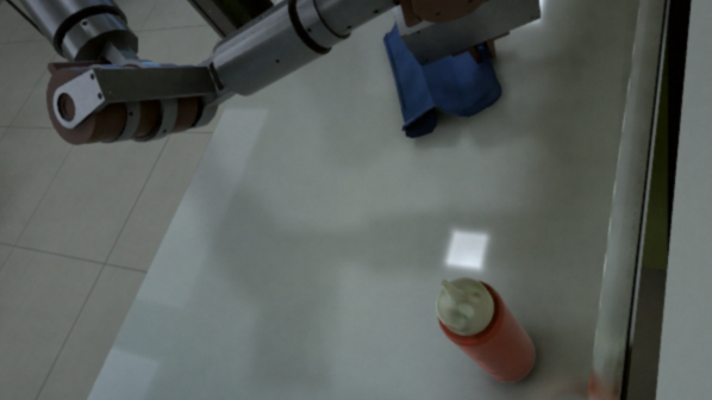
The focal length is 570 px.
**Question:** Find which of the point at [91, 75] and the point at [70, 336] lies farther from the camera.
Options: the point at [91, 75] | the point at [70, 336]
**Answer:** the point at [70, 336]

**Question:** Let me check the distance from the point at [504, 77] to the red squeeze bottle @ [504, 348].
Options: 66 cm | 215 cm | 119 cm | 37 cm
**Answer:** 37 cm

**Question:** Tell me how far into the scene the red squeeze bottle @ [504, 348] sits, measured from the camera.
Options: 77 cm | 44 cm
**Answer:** 44 cm

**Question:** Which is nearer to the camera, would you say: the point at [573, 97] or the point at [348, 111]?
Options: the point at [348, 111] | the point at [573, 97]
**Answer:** the point at [573, 97]

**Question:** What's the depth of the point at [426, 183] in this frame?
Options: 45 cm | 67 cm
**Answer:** 67 cm

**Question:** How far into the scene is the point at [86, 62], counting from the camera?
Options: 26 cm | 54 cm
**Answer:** 54 cm

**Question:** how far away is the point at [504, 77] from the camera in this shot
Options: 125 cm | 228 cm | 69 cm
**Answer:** 69 cm

